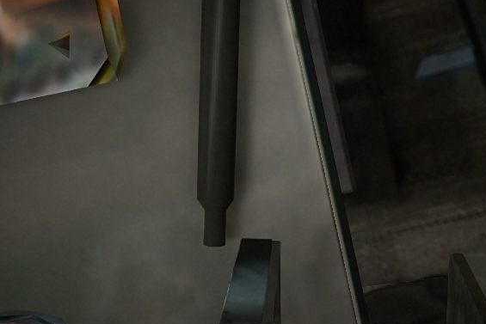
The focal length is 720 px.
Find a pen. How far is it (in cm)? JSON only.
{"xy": [224, 3], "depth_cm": 19.0}
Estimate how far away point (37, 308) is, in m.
0.221
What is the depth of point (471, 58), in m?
1.016
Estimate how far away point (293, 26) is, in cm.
19.9
